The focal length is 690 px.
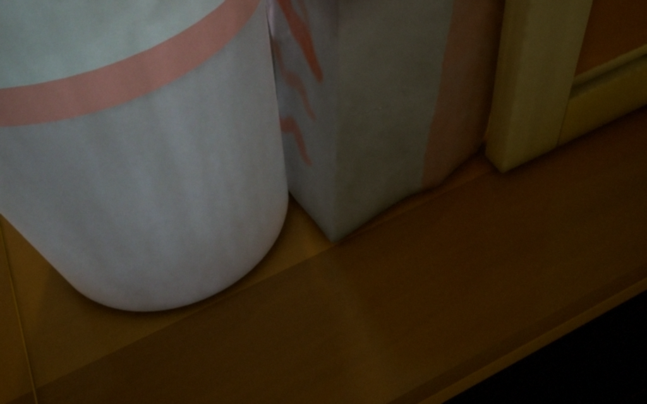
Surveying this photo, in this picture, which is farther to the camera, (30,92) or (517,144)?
(517,144)

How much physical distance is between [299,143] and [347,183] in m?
0.044

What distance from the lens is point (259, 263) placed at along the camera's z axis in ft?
1.432

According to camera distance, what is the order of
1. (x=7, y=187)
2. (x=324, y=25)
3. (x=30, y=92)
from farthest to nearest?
(x=324, y=25) > (x=7, y=187) > (x=30, y=92)

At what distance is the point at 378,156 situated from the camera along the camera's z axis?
1.345ft

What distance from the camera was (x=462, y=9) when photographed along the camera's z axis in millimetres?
358

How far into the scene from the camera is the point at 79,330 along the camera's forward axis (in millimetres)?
420

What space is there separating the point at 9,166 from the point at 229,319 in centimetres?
15.9

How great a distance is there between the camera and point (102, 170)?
0.310m

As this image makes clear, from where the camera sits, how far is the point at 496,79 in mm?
414

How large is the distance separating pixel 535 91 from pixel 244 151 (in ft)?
0.582

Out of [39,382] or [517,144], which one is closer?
[39,382]

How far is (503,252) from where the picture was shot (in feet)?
1.374

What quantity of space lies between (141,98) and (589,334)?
0.342 m

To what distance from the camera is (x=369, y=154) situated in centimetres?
40.6

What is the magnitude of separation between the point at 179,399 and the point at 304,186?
0.500ft

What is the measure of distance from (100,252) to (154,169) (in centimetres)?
6.9

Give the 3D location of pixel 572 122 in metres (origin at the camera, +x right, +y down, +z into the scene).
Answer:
(0.164, -0.052, 0.455)

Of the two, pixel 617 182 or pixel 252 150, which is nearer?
pixel 252 150

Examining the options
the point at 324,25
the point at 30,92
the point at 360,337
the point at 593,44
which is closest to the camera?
the point at 30,92

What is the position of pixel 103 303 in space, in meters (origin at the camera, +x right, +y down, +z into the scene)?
(-0.134, 0.062, 0.422)

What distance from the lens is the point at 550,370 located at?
0.482m

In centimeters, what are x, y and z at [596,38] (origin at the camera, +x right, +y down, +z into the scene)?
(16.4, -9.8, 41.5)
